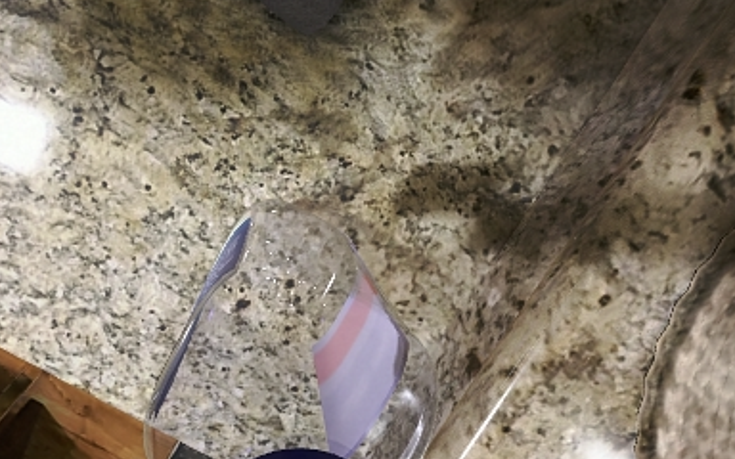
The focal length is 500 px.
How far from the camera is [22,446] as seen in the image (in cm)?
124.4

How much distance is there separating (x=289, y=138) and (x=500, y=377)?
8.50 inches

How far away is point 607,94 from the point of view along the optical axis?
0.413 meters

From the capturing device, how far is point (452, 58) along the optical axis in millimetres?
388

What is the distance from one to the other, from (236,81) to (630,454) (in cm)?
35.4

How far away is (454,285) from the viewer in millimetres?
430

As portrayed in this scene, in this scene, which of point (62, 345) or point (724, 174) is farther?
point (62, 345)

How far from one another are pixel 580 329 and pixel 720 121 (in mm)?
139

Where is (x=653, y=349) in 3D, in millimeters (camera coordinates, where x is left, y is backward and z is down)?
(-162, -334, 67)

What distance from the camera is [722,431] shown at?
350mm

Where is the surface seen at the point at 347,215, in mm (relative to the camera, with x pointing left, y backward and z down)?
(20, -399, -13)

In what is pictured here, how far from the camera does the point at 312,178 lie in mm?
387

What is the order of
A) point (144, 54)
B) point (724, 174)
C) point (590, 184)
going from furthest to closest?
point (590, 184) > point (144, 54) > point (724, 174)

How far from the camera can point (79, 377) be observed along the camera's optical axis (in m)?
0.385

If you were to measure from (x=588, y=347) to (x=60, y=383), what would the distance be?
4.403 feet

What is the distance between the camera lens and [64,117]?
0.337 m

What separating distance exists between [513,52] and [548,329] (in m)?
0.209

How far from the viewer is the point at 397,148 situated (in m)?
0.395

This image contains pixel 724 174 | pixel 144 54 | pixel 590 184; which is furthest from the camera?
pixel 590 184

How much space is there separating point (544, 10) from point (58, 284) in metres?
0.435

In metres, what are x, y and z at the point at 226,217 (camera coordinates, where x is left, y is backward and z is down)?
(0.114, -0.380, -0.011)

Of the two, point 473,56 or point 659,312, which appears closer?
point 659,312
